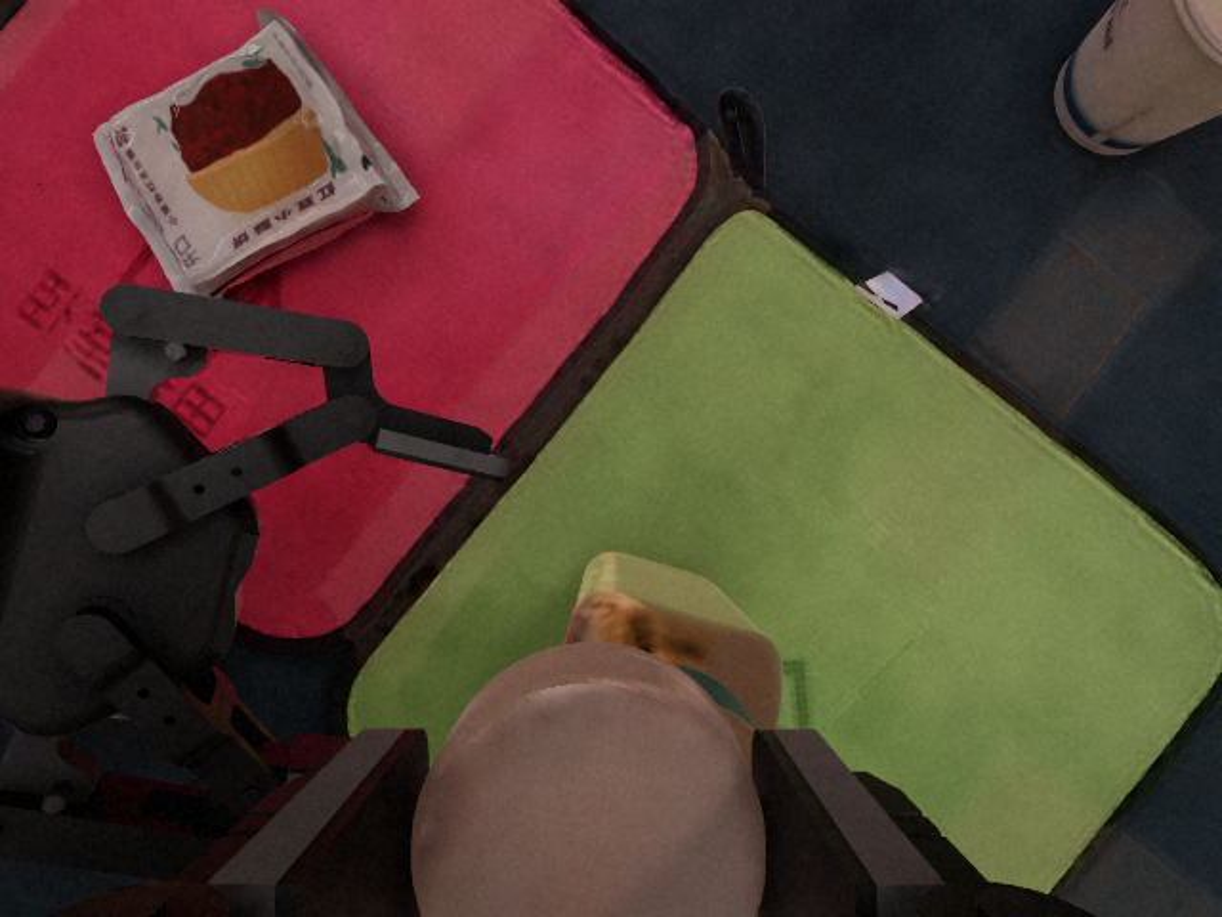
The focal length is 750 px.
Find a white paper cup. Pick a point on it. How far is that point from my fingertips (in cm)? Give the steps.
Where the fingertips would meet: at (588, 832), depth: about 8.5 cm
White paper cup: at (1138, 94), depth: about 28.3 cm
Ahead = object depth - fingertip depth = 28.3 - 8.5 = 19.8 cm
Right of the fingertips: about 20.1 cm
Down from the fingertips: about -17.9 cm
Total distance = sqrt(ahead^2 + right^2 + down^2) = sqrt(19.8^2 + 20.1^2 + (-17.9)^2) = 33.4 cm
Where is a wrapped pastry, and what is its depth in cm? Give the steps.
Position in the image: (205, 159)
Edges: (149, 243), (347, 97)
Span in the image = sqrt((347 - 149)^2 + (243 - 97)^2) = 246 px
True span: about 9.9 cm
Depth = focal length * true span / span in the image = 750 * 9.9 / 246 = 30.2 cm
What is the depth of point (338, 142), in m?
0.295
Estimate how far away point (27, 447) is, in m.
0.170
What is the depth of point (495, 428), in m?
0.321
